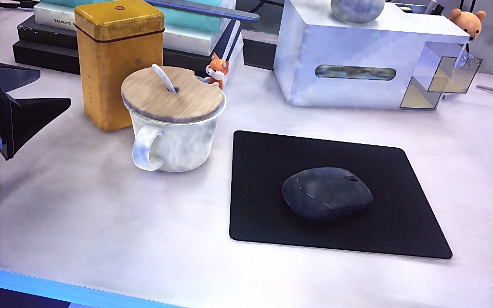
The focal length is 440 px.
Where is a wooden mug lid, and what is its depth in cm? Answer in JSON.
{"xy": [165, 107], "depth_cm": 42.8}
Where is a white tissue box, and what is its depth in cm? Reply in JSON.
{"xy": [356, 77], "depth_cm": 60.7}
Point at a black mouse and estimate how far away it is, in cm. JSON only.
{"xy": [306, 198], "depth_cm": 42.3}
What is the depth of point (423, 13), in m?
0.69
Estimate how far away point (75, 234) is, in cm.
39.1
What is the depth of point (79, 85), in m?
0.59
